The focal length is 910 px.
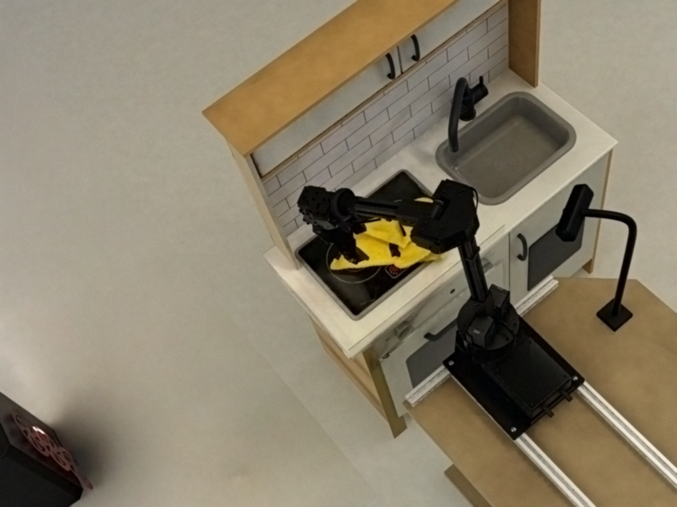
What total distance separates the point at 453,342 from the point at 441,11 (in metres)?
0.737

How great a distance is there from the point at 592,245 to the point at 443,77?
586 mm

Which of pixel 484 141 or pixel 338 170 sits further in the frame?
pixel 484 141

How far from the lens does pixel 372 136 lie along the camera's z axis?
1708mm

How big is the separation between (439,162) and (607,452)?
63.1 cm

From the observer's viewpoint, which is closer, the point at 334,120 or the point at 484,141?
the point at 334,120

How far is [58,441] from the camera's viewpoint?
218.0 centimetres

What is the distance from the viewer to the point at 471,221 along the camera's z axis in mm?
1227

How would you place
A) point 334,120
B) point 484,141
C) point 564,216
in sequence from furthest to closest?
point 484,141, point 334,120, point 564,216

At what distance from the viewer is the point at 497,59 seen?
5.933 feet

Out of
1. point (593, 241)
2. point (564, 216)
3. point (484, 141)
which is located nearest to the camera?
point (564, 216)

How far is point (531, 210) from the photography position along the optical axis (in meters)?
1.690

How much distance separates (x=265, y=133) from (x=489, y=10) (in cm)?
49.5

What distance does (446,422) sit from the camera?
1536mm

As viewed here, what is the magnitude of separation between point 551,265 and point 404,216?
2.501 ft

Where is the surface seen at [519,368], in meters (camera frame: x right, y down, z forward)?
(0.294, 0.186, 1.472)

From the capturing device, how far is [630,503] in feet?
4.674

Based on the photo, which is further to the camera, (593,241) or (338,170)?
(593,241)

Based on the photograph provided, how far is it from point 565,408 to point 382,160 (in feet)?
1.955

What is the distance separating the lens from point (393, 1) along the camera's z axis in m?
1.415

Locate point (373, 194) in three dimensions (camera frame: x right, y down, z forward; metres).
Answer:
(0.067, -0.115, 1.760)

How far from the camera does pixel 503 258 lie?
175.6cm

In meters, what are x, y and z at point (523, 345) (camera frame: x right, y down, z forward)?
(0.303, 0.151, 1.490)
